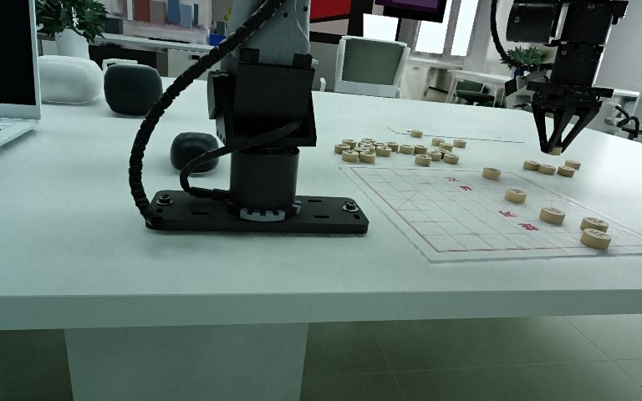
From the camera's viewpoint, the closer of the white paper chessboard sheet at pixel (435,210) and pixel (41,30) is the white paper chessboard sheet at pixel (435,210).
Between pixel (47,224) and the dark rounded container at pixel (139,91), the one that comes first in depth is pixel (47,224).
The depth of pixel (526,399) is 1211 mm.
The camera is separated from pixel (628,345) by 1511 mm.
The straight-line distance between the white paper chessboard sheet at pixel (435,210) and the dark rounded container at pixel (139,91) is 549 mm.
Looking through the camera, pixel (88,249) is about 313 mm away.
